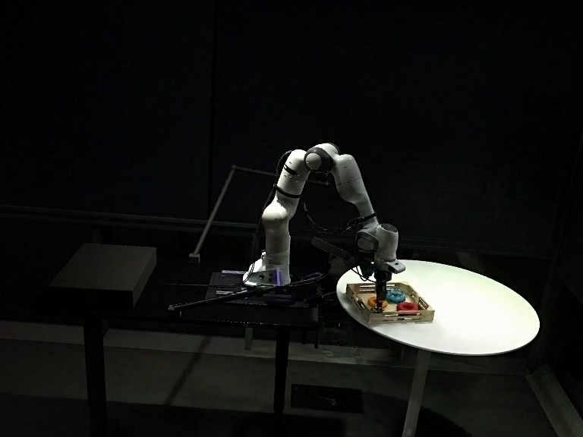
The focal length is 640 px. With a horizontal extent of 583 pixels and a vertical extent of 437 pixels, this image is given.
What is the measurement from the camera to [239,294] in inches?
93.41

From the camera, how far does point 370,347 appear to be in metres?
4.469

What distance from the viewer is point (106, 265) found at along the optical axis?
9.493ft

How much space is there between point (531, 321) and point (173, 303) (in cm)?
157.8

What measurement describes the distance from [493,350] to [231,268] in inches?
50.44

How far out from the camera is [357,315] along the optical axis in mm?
2734

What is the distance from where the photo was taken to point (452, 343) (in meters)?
2.586

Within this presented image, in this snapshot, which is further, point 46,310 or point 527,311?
point 527,311

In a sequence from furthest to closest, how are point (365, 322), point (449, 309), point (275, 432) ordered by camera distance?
1. point (275, 432)
2. point (449, 309)
3. point (365, 322)

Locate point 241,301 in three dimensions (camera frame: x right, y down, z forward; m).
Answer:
(-0.218, 0.364, 2.805)

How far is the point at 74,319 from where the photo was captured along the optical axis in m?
2.674

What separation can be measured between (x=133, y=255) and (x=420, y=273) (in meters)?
1.406

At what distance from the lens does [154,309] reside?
106.95 inches

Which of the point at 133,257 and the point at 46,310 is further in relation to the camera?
the point at 133,257

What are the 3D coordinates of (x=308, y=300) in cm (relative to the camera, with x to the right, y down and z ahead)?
(7.5, 36.1, 280.9)

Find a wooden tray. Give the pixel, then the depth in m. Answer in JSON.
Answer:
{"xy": [391, 311], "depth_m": 2.794}

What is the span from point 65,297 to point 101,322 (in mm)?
376

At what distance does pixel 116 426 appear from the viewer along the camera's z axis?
3.443 meters
